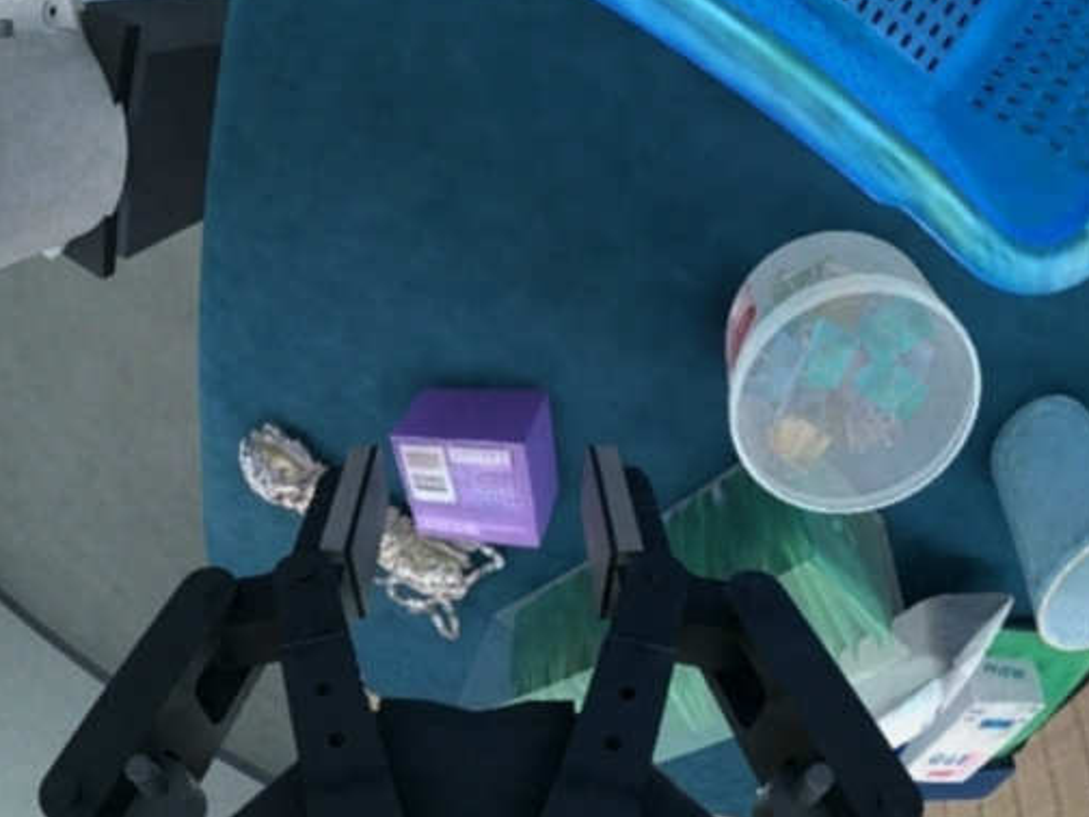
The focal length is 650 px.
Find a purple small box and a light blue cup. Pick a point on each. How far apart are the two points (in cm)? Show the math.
Purple small box: pixel (500, 485), depth ≈ 30.1 cm
Light blue cup: pixel (1074, 582), depth ≈ 20.8 cm
Gap in the image plane ≈ 27.9 cm
Depth gap = 30.1 − 20.8 = 9.3 cm
Straight-line distance = √(gap in the image plane² + depth gap²) = √(27.9² + 9.3²) = 29.4 cm
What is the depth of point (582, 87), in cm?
25.3
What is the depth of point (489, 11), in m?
0.248
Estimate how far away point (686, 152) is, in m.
0.253
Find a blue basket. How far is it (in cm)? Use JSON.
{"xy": [1014, 210], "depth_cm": 14.7}
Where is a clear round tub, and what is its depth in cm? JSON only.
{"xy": [753, 297], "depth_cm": 24.5}
